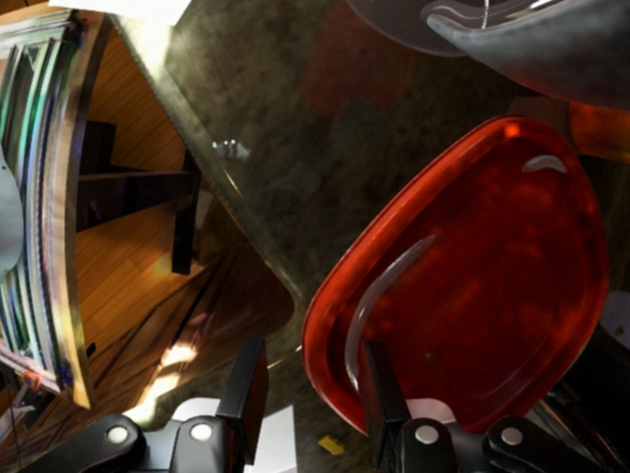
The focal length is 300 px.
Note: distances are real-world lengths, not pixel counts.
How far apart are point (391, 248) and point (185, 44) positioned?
17.4 centimetres

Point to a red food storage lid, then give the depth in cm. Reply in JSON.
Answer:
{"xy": [494, 218], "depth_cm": 9.7}

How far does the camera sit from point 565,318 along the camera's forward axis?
115 millimetres

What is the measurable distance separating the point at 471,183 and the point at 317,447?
0.855 ft

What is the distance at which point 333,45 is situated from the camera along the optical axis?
0.524 ft

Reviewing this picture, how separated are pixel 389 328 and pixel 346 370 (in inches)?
0.99

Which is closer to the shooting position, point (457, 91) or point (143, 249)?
point (457, 91)

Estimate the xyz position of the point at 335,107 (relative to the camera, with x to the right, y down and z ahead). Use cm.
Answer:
(1.2, -7.8, 16.9)

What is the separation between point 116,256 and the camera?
3.477 ft

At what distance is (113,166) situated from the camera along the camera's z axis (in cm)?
89.1

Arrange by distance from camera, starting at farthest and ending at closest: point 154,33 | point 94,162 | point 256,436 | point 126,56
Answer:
point 126,56 > point 94,162 > point 154,33 > point 256,436

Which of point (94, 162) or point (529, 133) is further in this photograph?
point (94, 162)

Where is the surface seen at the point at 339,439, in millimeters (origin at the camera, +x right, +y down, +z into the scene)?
(22, 187, 230)

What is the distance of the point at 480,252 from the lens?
0.099 metres

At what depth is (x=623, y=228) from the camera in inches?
8.78

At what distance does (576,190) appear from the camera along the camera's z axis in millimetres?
100

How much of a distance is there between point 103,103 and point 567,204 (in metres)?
1.385

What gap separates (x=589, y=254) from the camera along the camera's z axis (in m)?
0.114
